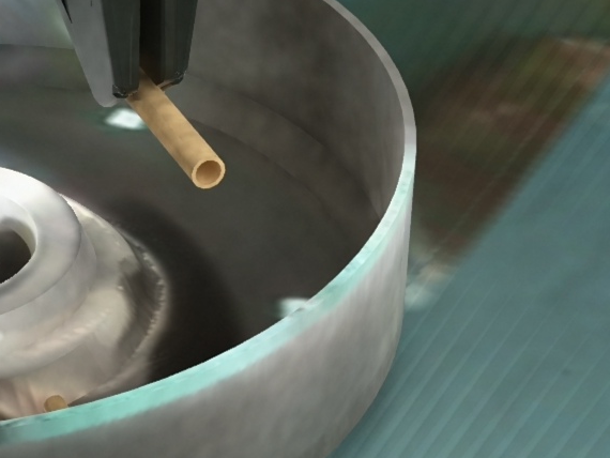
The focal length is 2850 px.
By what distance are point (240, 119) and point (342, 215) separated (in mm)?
29

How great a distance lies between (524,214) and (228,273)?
0.05m

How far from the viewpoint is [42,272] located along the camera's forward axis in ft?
1.28

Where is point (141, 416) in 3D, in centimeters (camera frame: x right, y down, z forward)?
(-1.9, 2.2, 34.2)

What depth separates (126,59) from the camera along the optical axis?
37.0 cm

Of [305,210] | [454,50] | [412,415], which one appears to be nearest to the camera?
[412,415]

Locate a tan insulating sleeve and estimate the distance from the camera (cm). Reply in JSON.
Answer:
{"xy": [181, 131], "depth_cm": 36.8}

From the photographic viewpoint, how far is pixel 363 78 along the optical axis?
1.350ft

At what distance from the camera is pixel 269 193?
427 millimetres

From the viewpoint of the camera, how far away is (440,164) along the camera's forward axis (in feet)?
1.44

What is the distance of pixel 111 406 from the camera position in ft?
1.11

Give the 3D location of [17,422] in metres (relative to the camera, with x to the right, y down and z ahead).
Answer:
(-0.034, 0.023, 0.336)

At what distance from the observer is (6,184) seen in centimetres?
40.9

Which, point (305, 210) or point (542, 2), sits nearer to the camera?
point (305, 210)

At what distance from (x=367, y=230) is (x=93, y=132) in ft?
0.17

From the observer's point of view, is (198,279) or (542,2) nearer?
(198,279)

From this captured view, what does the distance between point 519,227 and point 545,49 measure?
0.170 feet

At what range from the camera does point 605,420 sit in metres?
0.39
